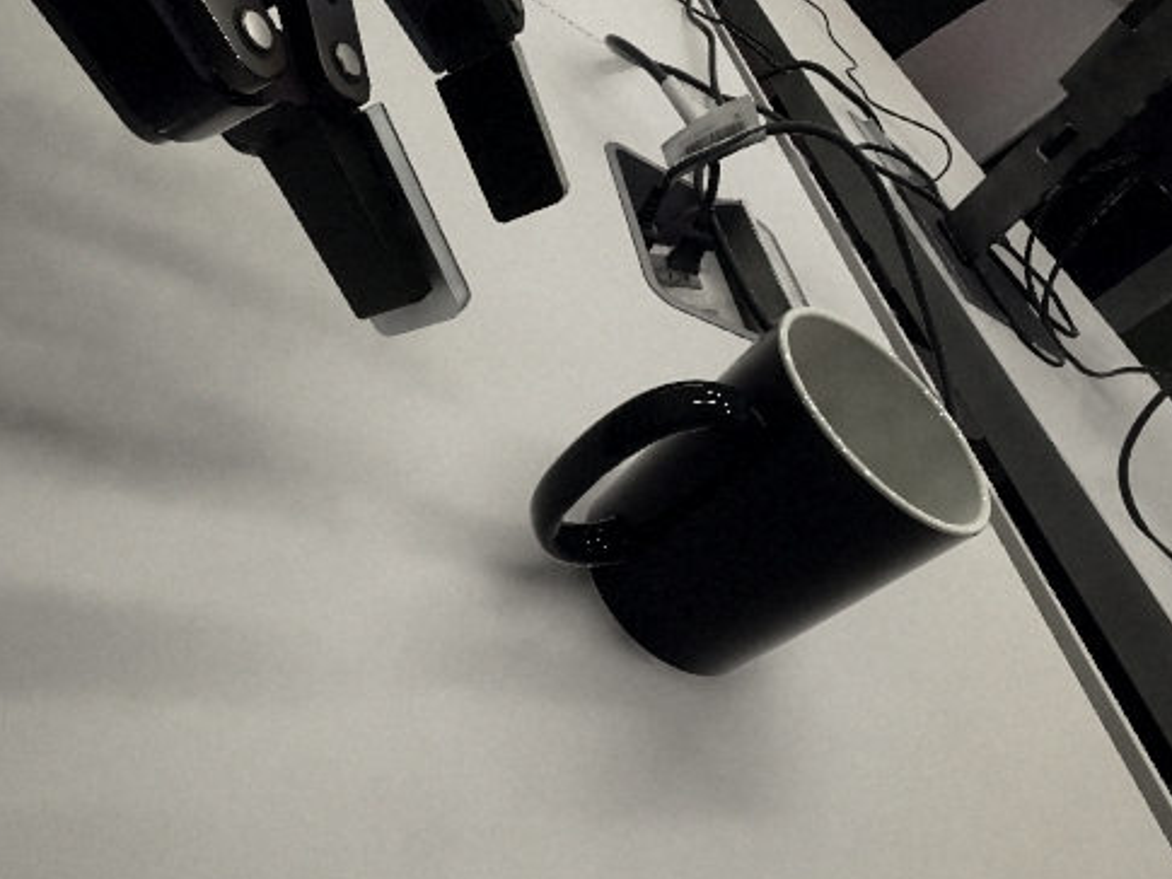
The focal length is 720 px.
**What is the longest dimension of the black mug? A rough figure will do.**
~13 cm.

